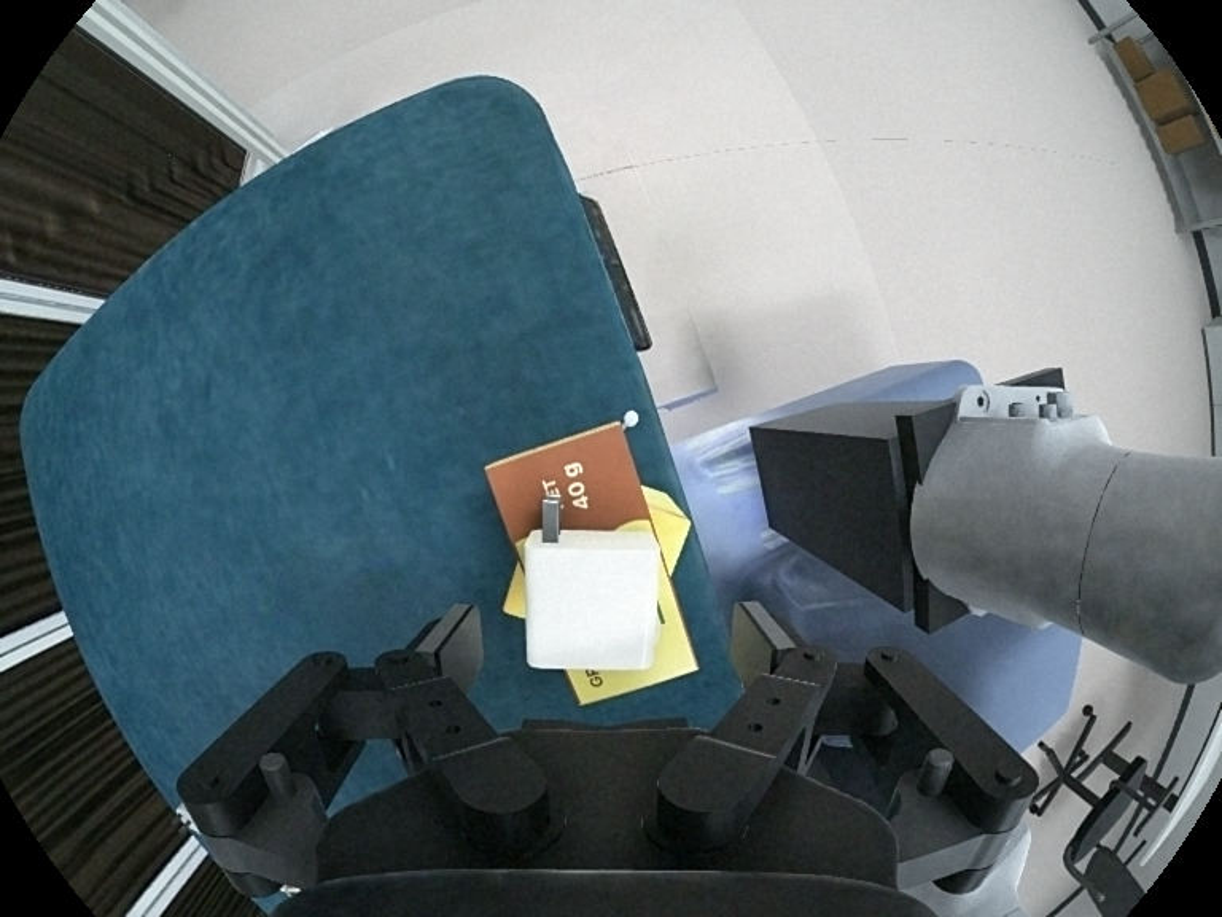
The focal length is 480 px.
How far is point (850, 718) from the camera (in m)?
0.089
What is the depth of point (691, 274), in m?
0.931
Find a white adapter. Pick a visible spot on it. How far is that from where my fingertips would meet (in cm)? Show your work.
Where the fingertips would meet: at (606, 630), depth: about 14.6 cm
White adapter: at (573, 580), depth: about 16.8 cm
Ahead = object depth - fingertip depth = 16.8 - 14.6 = 2.2 cm
Right of the fingertips: about -1.2 cm
Down from the fingertips: about -1.1 cm
Total distance = sqrt(ahead^2 + right^2 + down^2) = sqrt(2.2^2 + (-1.2)^2 + (-1.1)^2) = 2.7 cm
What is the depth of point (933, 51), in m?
0.889
